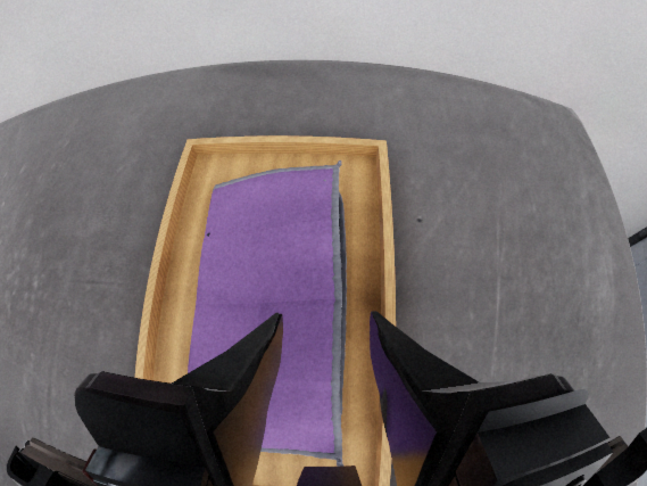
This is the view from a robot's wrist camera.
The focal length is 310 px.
| the wooden tray wall at pixel (258,147) range from camera | 28.6 cm |
| camera range gap pixel (497,47) over pixel (179,348) | 8.9 cm |
| distance camera to pixel (486,376) | 22.1 cm |
| which nearer pixel (306,72) vs pixel (246,255) | pixel (246,255) |
| pixel (618,233) camera range | 27.8 cm |
